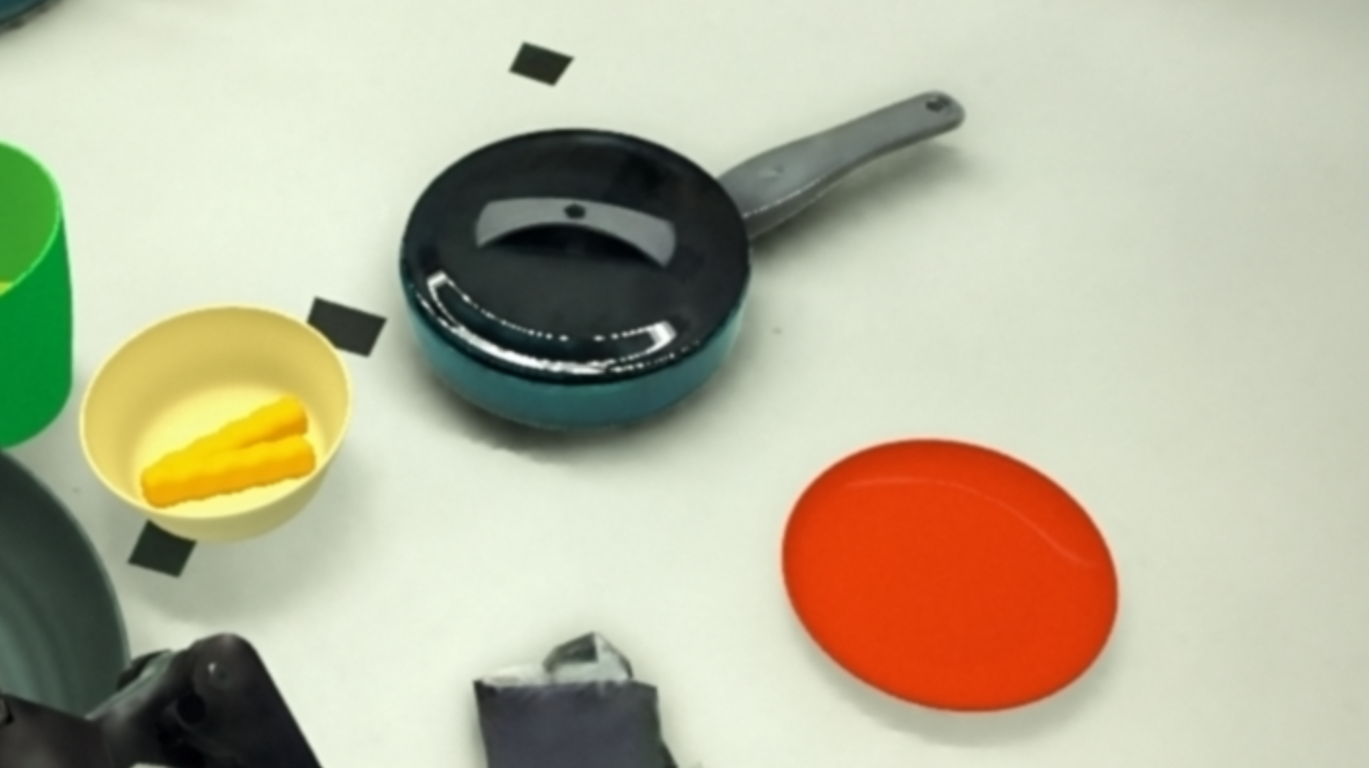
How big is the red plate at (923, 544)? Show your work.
Actual size ≈ 9.6 cm
Opposite edges: (782, 575), (1114, 575)
Apparent size = 1114 - 782 = 332 px
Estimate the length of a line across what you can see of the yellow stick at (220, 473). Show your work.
Actual size ≈ 5.3 cm
Opposite edges: (142, 490), (313, 454)
Apparent size = √((313 - 142)² + (490 - 454)²) = 175 px
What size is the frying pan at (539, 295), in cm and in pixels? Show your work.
Actual size ≈ 11.2 cm
Opposite edges: (401, 254), (750, 254)
Apparent size = 750 - 401 = 349 px
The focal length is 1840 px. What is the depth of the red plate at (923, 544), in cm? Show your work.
Depth = focal length · actual size / apparent size = 1840 · 9.6 / 332 = 53.2 cm
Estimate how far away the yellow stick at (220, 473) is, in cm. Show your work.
Depth = focal length · actual size / apparent size = 1840 · 5.3 / 175 = 55.7 cm
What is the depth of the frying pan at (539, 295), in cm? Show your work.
Depth = focal length · actual size / apparent size = 1840 · 11.2 / 349 = 59.0 cm
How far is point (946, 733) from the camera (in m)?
0.520
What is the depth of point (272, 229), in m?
0.652
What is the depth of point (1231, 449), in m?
0.576
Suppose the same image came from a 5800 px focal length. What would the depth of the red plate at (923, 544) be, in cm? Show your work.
Depth = focal length · actual size / apparent size = 5800 · 9.6 / 332 = 167.7 cm
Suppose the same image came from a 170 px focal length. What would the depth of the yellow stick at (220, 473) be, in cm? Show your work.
Depth = focal length · actual size / apparent size = 170 · 5.3 / 175 = 5.1 cm
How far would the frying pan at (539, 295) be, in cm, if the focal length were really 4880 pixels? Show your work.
Depth = focal length · actual size / apparent size = 4880 · 11.2 / 349 = 156.6 cm
